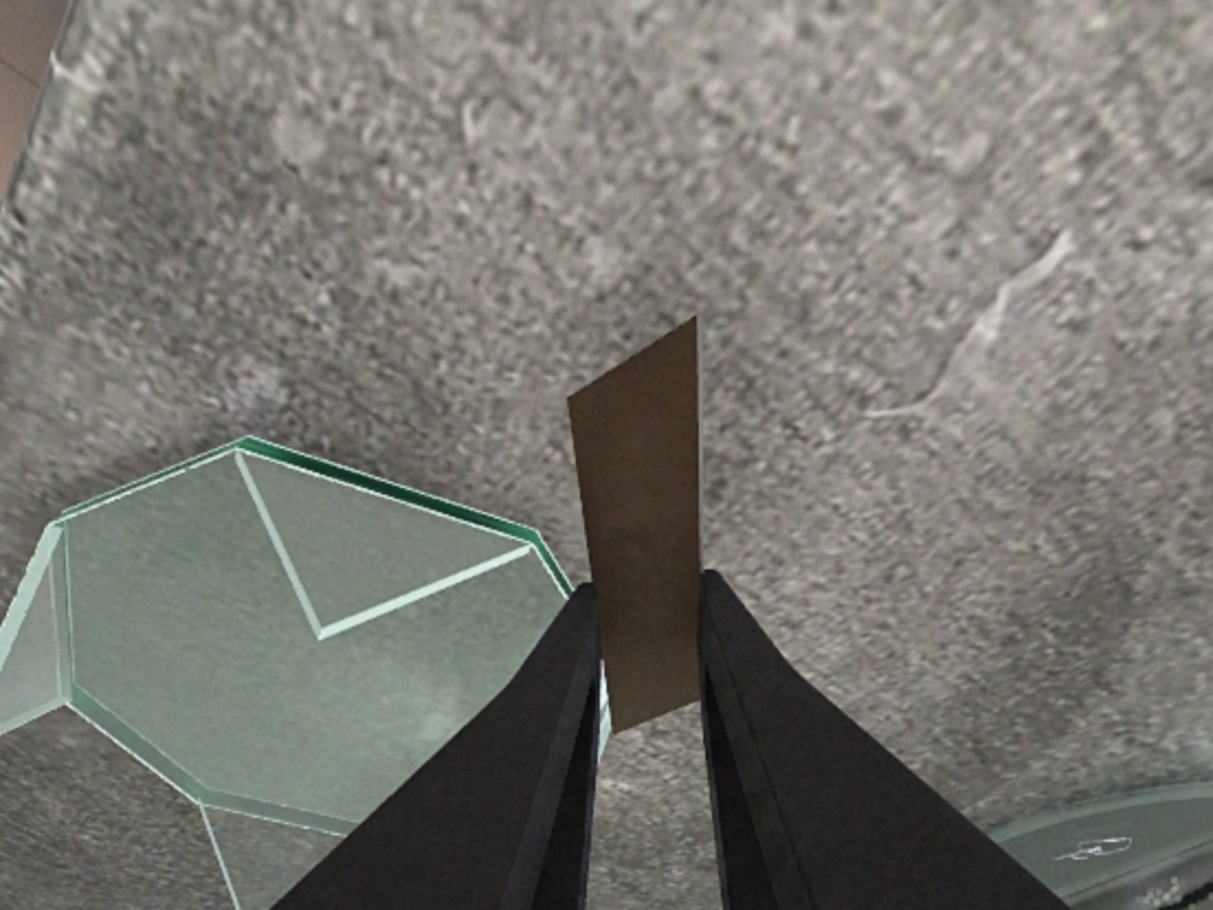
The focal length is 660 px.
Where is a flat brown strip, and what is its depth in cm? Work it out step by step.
Pixel: (627, 495)
Opposite edges: (584, 523), (702, 523)
Apparent size = 702 - 584 = 118 px
True size ~ 1.8 cm
Depth = focal length * true size / apparent size = 660 * 1.8 / 118 = 10.1 cm
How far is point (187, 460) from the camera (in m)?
0.145
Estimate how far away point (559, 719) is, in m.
0.071
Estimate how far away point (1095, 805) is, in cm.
20.6
